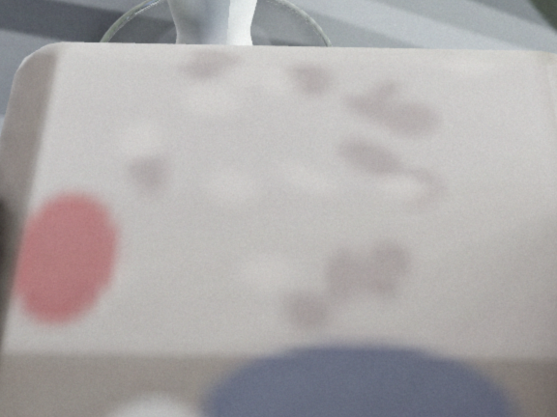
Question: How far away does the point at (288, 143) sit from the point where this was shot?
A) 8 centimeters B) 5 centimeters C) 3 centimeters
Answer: A) 8 centimeters

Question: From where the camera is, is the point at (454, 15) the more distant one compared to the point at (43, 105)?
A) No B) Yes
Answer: B) Yes

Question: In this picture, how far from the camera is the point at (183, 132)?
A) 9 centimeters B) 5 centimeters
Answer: A) 9 centimeters

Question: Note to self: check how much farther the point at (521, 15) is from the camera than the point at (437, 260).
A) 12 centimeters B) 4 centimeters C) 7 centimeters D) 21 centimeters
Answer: A) 12 centimeters

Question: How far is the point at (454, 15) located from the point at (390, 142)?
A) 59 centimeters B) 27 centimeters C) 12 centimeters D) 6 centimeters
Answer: C) 12 centimeters

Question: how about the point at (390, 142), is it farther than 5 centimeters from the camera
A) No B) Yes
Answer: B) Yes

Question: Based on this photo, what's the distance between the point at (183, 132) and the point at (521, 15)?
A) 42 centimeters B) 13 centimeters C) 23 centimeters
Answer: B) 13 centimeters

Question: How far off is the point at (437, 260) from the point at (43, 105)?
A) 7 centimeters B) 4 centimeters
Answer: B) 4 centimeters

